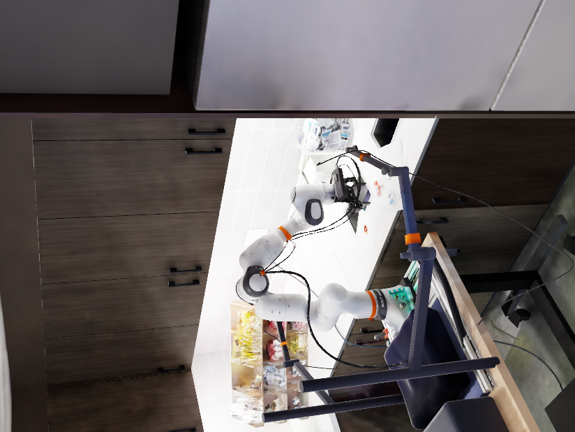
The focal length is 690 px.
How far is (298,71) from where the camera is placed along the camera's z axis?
217.5cm

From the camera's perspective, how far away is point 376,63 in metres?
2.239

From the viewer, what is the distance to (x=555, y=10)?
229.0 centimetres

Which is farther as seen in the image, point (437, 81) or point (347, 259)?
point (347, 259)

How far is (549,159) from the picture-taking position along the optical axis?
2.874 m

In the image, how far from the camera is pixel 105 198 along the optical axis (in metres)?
2.914

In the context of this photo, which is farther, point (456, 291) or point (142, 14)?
point (456, 291)

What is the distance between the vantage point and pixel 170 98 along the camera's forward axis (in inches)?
88.38

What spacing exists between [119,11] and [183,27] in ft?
1.048

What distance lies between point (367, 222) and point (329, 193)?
0.309m

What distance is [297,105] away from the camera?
2267 mm

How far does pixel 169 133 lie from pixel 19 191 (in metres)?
0.656

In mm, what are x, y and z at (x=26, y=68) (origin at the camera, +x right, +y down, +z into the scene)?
(-778, -439, 2038)

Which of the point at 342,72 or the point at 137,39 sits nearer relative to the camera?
the point at 137,39

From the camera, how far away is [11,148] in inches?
102.88

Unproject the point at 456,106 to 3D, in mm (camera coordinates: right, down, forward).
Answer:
(600, -389, 2470)

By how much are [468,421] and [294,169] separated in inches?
64.94
